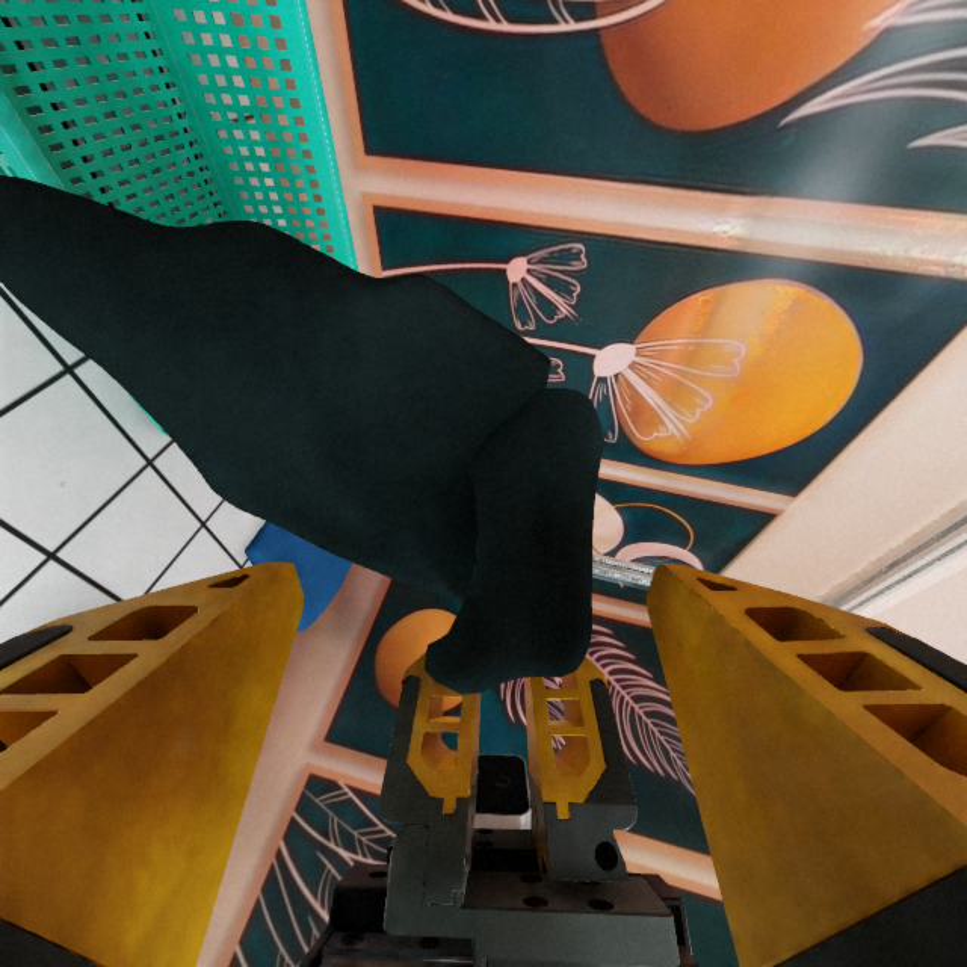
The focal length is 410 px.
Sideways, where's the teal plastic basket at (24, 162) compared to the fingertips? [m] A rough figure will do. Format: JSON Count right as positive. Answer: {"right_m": -0.19}
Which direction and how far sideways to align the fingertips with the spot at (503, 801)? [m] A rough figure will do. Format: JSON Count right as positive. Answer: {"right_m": 0.01}
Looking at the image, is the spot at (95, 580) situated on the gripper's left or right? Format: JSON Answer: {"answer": "left"}
